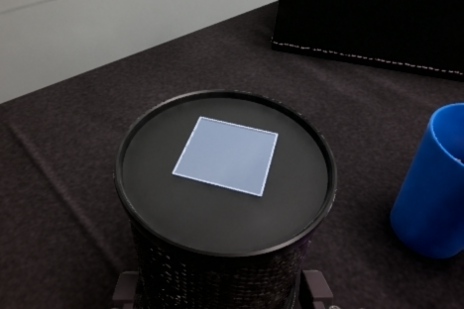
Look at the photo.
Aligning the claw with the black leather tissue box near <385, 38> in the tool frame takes 6.6 in to the right and 3.5 in up.
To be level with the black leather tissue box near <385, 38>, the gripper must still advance 9.0 in.
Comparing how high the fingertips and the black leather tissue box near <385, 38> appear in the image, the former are lower.
